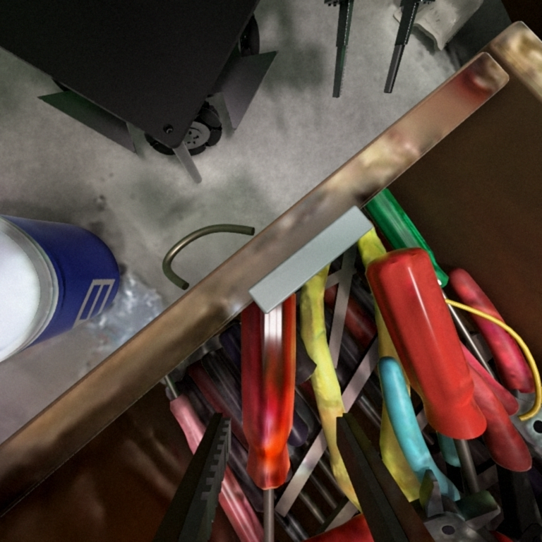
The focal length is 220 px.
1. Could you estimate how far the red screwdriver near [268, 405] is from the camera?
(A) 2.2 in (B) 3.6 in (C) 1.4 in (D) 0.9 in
(B)
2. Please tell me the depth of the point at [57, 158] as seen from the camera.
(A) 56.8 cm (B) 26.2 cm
(A)
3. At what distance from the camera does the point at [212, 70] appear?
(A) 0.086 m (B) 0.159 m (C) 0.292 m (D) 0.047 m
(C)
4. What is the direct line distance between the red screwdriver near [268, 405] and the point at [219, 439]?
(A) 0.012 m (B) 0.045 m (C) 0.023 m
(C)
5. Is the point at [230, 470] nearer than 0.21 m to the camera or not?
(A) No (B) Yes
(B)
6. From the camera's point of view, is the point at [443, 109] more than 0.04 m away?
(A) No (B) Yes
(B)
